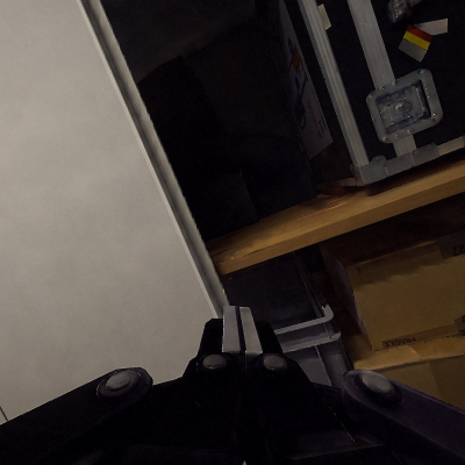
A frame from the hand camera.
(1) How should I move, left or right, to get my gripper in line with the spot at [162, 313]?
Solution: left
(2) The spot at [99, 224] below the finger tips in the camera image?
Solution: no
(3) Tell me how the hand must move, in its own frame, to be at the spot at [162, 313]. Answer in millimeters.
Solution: left by 125 millimeters, down by 115 millimeters and forward by 314 millimeters
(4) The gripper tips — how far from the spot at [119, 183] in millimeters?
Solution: 365 millimeters
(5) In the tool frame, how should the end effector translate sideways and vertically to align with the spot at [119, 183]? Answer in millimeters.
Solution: left by 190 millimeters and up by 122 millimeters
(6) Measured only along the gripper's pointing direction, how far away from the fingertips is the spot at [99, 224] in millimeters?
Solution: 307 millimeters
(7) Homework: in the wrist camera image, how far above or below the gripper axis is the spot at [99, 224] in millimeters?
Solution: up by 51 millimeters
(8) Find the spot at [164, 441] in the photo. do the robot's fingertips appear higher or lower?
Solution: higher
